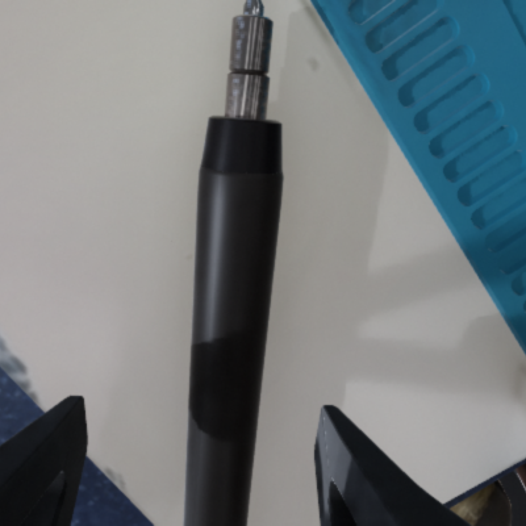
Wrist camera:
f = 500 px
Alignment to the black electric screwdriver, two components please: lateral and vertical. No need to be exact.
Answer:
Jog 1 cm right and 3 cm up.
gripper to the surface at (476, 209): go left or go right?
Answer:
It's right for the surface at (476, 209).
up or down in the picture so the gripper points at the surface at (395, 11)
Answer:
Up, in its own frame.
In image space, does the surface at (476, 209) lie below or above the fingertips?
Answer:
The surface at (476, 209) appears above the fingertips in the frame.
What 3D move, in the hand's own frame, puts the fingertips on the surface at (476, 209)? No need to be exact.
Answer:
The TCP reaches the surface at (476, 209) after a tool-frame translation of 6 cm right, 4 cm up and 3 cm forward.
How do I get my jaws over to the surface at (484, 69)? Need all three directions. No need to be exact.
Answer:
Travel 6 cm right, 7 cm up and 3 cm forward.
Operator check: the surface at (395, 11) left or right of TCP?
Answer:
Confirmed: right.
